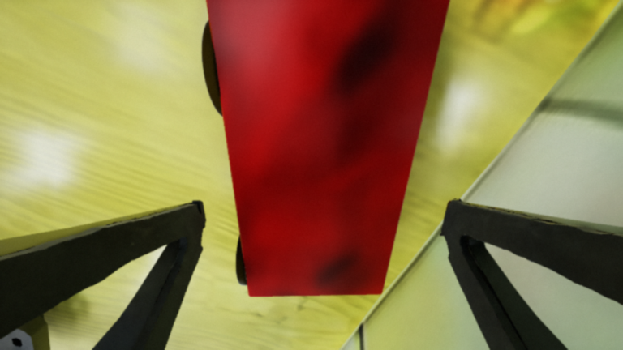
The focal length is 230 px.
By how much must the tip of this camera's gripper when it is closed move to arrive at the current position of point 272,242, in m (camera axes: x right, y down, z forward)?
(-0.024, 0.019, 0.030)

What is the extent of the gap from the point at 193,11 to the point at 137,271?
0.18 metres

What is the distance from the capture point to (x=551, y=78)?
11.6cm

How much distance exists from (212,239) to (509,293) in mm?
160

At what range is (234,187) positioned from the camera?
3.98 inches

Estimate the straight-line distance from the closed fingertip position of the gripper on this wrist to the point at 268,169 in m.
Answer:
0.03

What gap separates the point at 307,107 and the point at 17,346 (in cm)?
26.2

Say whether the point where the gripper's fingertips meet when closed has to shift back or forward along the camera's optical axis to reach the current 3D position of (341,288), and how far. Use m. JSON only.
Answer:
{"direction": "forward", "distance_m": 0.044}

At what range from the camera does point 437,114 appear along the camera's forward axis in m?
0.12

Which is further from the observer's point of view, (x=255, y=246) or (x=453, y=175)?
(x=453, y=175)

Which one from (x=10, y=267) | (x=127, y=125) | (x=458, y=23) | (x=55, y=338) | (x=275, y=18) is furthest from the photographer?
(x=55, y=338)

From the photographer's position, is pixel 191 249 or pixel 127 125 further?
pixel 127 125

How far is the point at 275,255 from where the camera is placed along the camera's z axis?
0.12 meters

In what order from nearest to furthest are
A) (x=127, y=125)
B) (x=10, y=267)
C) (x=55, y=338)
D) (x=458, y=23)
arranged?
1. (x=10, y=267)
2. (x=458, y=23)
3. (x=127, y=125)
4. (x=55, y=338)

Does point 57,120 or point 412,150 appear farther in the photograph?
point 57,120

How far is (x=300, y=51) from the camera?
7.9cm

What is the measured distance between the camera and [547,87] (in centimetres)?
11.8

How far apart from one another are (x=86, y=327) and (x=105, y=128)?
0.662 ft

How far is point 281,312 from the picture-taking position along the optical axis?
7.66 inches

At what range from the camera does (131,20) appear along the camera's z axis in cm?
10.6

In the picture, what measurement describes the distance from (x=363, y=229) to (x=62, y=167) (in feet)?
0.60

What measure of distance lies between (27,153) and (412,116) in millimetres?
214

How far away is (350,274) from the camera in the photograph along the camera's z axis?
4.86 inches

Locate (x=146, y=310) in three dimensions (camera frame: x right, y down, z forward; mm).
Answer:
(-44, 36, 60)

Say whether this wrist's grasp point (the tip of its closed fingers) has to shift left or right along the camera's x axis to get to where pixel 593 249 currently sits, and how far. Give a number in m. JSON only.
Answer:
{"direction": "right", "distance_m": 0.045}

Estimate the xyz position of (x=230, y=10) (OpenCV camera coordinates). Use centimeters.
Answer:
(-2.6, -5.4, 7.4)

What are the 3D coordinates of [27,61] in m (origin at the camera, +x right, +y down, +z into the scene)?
(-0.143, -0.057, 0.113)
